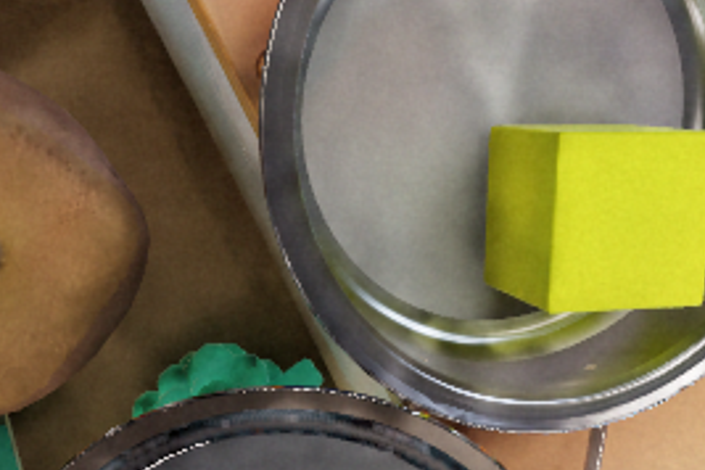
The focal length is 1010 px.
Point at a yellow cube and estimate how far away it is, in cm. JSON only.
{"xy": [576, 217], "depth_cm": 16.2}
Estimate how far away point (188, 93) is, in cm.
25.9
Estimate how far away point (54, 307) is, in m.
0.214
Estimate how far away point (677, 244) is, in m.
0.168
